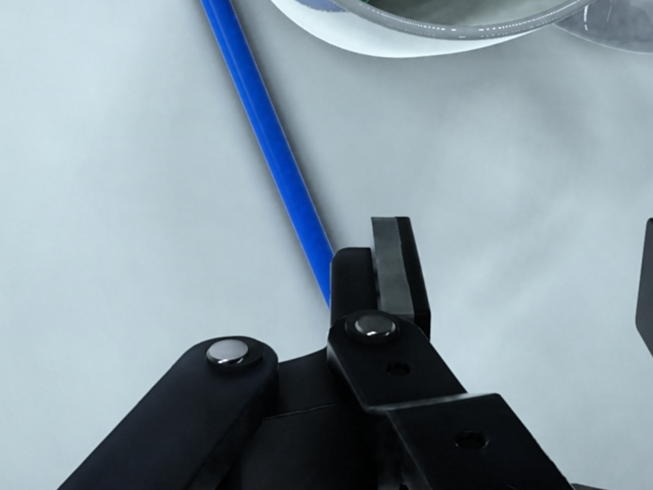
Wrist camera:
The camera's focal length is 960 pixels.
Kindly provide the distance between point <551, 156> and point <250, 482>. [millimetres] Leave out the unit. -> 196
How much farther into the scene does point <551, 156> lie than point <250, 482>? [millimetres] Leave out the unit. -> 172
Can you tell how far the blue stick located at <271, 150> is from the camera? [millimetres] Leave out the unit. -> 270
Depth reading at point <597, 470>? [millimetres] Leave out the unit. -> 300
